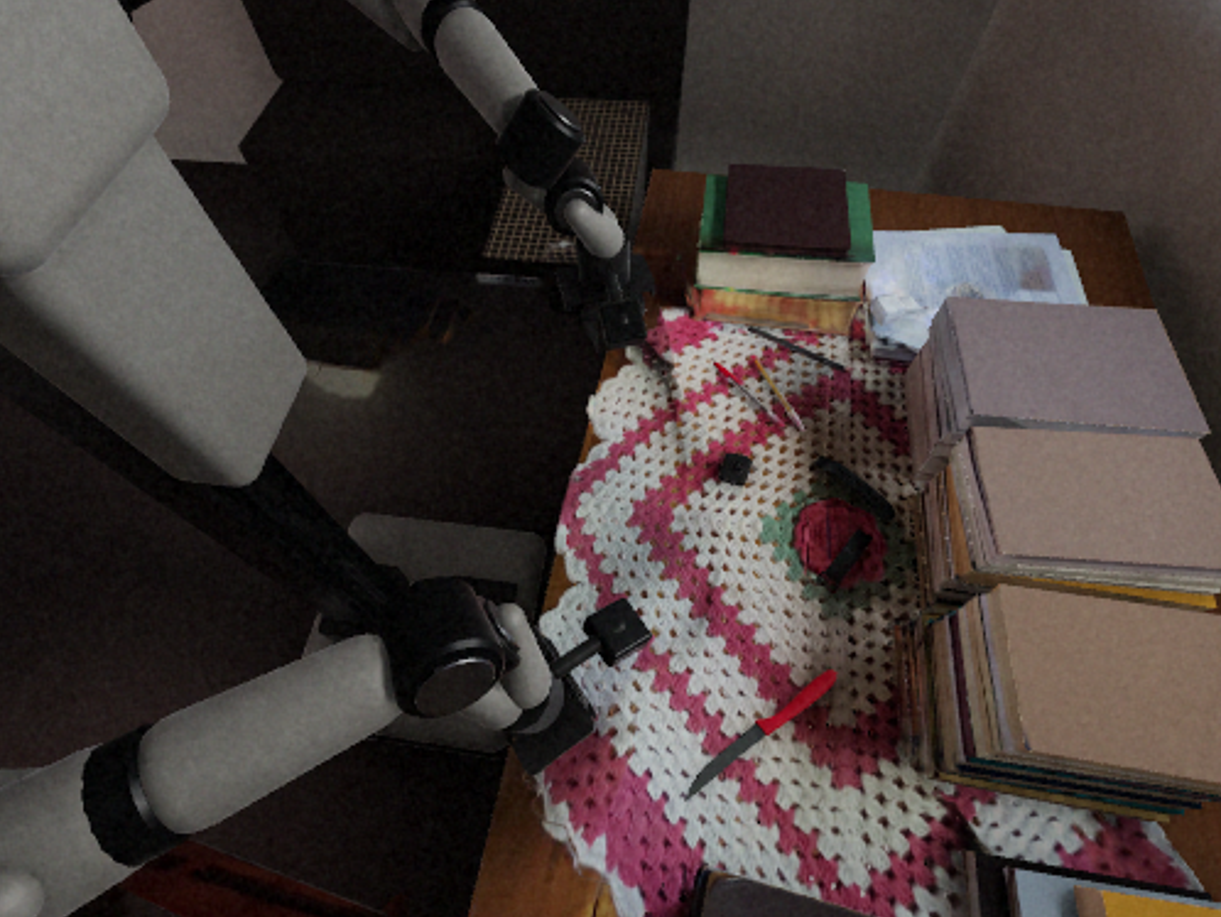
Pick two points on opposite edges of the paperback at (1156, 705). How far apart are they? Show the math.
Real span ≈ 14.4 cm
Endpoints: (1146, 776), (1170, 608)
Apparent span = √((1170 − 1146)² + (776 − 608)²) = 170 px
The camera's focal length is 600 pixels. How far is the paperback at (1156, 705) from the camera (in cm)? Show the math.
Distance = focal length × real span ÷ apparent span = 600 × 14.4 ÷ 170 = 50.8 cm
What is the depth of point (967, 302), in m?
0.707
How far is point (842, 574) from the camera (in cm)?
70.5
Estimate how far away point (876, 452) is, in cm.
79.9
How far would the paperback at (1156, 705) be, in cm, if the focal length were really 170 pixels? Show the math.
Distance = focal length × real span ÷ apparent span = 170 × 14.4 ÷ 170 = 14.4 cm
